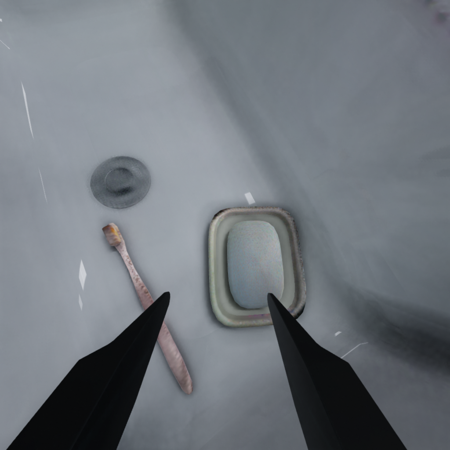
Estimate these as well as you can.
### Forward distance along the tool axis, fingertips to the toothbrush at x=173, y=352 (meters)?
0.03 m

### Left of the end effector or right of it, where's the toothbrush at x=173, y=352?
left

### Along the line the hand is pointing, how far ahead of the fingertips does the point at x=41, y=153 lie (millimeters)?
115 mm

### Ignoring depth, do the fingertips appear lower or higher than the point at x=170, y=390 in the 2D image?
higher

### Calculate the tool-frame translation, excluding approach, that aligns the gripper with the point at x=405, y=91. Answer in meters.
right 0.12 m, then up 0.11 m

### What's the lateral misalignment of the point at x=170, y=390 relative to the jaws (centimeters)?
left 5 cm

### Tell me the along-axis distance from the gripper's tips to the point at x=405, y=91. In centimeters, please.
5 cm

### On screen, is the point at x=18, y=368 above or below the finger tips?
below

